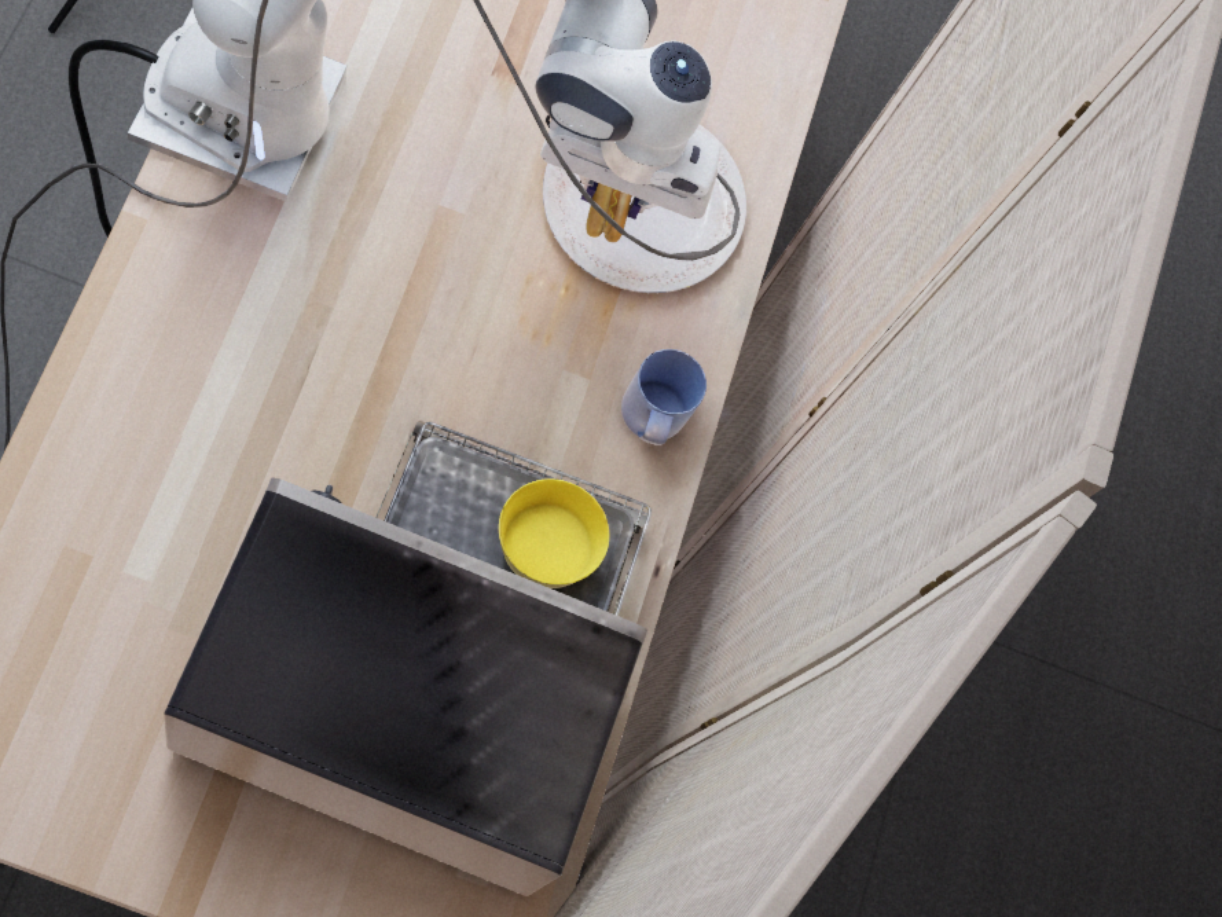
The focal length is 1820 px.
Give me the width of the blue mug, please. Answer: Roughly 0.08 metres
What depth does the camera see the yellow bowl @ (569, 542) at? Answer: Roughly 1.99 metres
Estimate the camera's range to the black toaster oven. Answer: Roughly 1.82 metres
